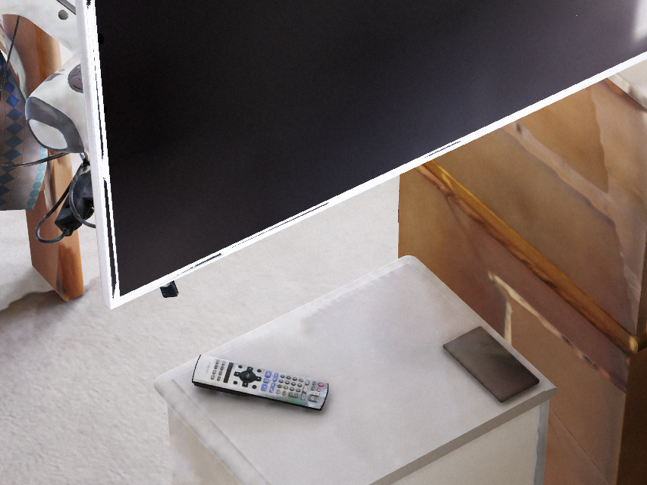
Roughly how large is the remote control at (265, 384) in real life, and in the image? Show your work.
Actual span ~ 19.3 cm
Endpoints: (194, 369), (326, 398)
Span in pixels = sqrt((326 - 194)**2 + (398 - 369)**2) = 135 px
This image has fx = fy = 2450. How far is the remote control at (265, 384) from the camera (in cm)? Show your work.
Depth = focal length * actual span / span in pixels = 2450 * 19.3 / 135 = 350.3 cm
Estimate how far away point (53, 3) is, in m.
3.264
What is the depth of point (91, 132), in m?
2.574
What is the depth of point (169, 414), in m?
3.527
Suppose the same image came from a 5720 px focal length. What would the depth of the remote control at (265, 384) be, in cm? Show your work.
Depth = focal length * actual span / span in pixels = 5720 * 19.3 / 135 = 817.7 cm
